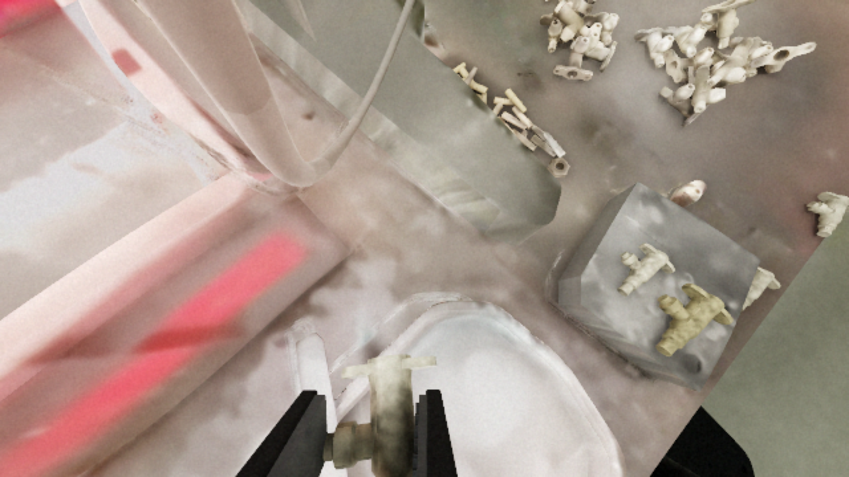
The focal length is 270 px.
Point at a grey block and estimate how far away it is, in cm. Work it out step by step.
Location: (698, 256)
Opposite edges: (619, 351), (701, 220)
Size in the image = sqrt((701 - 619)^2 + (351 - 220)^2) = 155 px
Real size: about 14.4 cm
Distance from the camera = focal length * real size / size in the image = 270 * 14.4 / 155 = 25.1 cm
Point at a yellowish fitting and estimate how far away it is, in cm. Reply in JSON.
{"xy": [706, 302], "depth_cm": 21.8}
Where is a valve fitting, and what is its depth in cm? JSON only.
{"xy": [365, 440], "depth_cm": 7.9}
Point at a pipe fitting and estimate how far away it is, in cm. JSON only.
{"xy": [553, 32], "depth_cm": 34.2}
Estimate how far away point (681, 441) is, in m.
0.57
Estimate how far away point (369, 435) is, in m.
0.08
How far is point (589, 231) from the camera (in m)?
0.29
